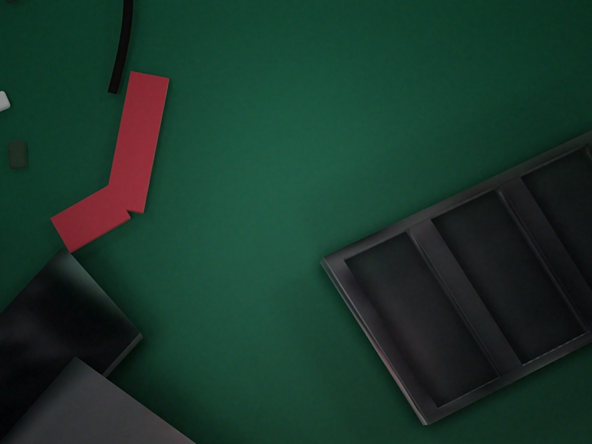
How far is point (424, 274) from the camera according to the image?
3.665ft

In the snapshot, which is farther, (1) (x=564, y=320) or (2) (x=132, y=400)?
(1) (x=564, y=320)

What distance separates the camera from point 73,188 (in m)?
1.124

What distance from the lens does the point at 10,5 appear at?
1.135m

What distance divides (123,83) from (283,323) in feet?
0.541

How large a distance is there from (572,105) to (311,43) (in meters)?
0.155

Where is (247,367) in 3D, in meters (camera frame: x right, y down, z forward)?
(-0.027, 0.082, 1.117)

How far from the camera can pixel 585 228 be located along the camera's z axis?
1.124m

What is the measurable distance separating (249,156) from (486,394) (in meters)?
0.191

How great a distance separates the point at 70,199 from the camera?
1123mm

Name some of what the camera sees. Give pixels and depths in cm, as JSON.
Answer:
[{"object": "black compartment tray", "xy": [528, 306], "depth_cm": 111.8}]

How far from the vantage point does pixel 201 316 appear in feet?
3.671

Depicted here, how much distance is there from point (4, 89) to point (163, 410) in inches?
8.03

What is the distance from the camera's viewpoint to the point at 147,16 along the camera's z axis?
3.733ft

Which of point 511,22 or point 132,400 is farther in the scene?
point 511,22

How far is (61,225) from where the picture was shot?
1.114 metres

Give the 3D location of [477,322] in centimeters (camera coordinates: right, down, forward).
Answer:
(10.0, 5.5, 109.2)
